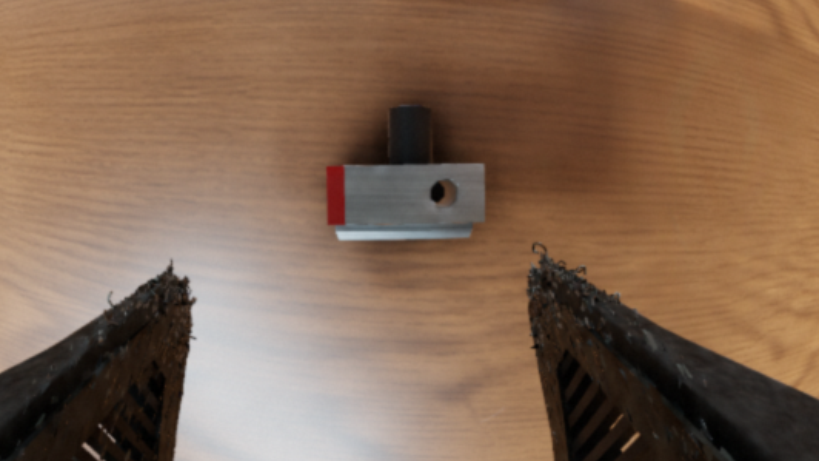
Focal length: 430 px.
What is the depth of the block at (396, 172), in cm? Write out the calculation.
Physical size ≈ 4.8 cm
Edge pixels: (326, 172), (484, 172)
Size in pixels = 484 - 326 = 158 px
Depth = focal length · physical size / size in pixels = 430 · 4.8 / 158 = 13.1 cm
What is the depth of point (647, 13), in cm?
14.8
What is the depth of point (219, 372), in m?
0.155
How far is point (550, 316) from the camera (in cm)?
7.3
